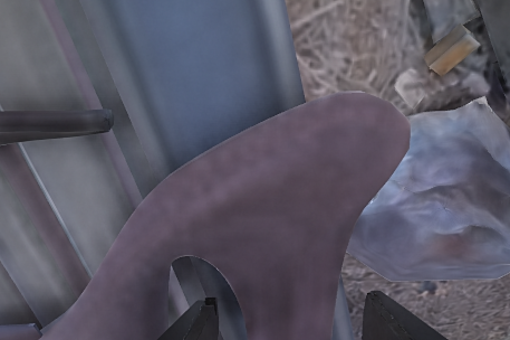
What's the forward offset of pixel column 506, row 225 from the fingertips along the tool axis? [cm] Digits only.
28.7
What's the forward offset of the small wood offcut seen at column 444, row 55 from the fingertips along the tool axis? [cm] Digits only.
34.3
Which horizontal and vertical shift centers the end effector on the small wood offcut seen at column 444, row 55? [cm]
right 19.0; up 3.5
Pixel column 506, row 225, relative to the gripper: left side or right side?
right
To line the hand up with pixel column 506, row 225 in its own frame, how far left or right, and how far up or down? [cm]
right 27.1; down 15.5
